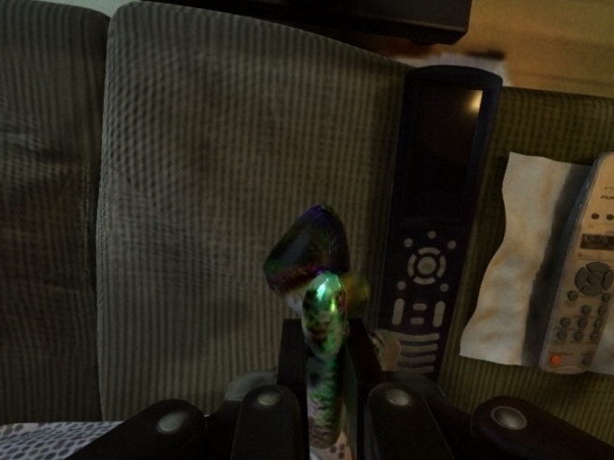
From the lens, the silver remote seen at (x=586, y=281) is about 26.2cm away.
The TCP must translate sideways to align with the silver remote seen at (x=586, y=281), by 20.2cm to the right.
